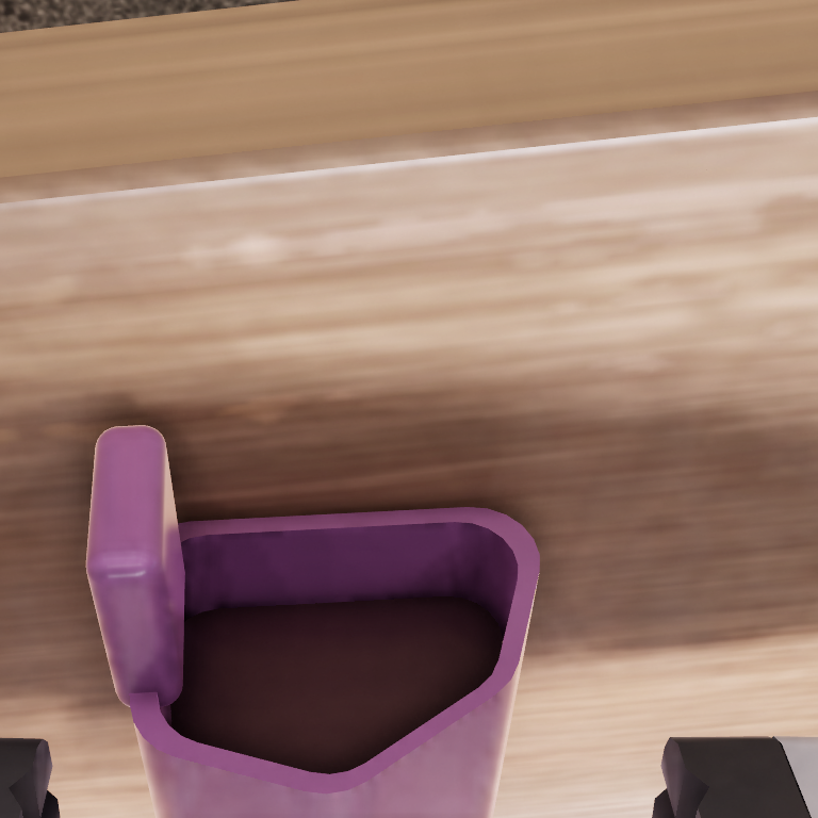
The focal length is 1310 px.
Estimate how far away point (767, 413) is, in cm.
12.0
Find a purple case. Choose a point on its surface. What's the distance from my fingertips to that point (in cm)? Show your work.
Where the fingertips would meet: at (356, 772), depth ≈ 12.9 cm
Purple case: at (192, 616), depth ≈ 13.3 cm
Forward = object depth − fingertip depth = 13.3 − 12.9 = 0.4 cm
Right of the fingertips ≈ -1.7 cm
Down from the fingertips ≈ -1.5 cm
Straight-line distance = √(forward² + right² + down²) = √(0.4² + (-1.7)² + (-1.5)²) = 2.3 cm
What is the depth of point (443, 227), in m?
0.102
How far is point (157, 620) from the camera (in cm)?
10.6
